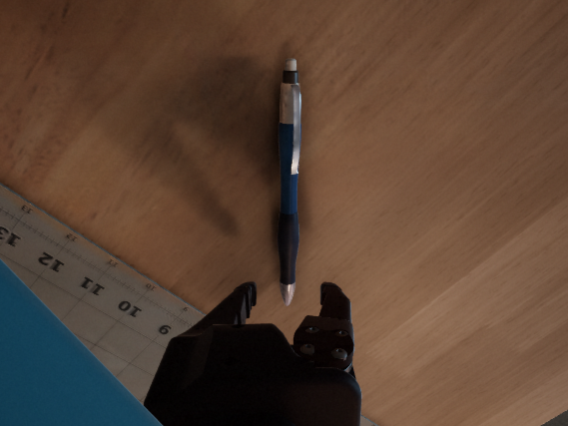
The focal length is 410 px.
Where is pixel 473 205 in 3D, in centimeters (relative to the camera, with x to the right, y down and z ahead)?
(10.8, -0.5, 23.2)

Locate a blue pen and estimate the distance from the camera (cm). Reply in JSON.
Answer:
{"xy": [286, 217], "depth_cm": 21.4}

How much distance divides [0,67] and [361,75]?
0.537 ft

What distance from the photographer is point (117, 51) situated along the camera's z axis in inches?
7.24

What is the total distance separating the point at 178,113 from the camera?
0.649ft

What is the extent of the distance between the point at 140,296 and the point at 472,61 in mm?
219

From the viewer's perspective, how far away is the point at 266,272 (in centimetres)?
24.3

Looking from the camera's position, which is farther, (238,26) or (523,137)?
(523,137)

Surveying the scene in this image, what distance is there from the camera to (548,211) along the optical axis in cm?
23.7

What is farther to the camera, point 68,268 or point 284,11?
point 68,268

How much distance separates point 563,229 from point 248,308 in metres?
0.194

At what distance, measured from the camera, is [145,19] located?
0.179m

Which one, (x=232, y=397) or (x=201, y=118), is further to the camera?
(x=201, y=118)

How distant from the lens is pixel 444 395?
30.5 centimetres

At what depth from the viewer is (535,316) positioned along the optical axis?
274 millimetres

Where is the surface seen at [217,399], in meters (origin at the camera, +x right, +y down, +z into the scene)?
(-0.020, 0.055, 0.119)

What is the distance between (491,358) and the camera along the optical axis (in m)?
0.290

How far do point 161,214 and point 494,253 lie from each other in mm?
199
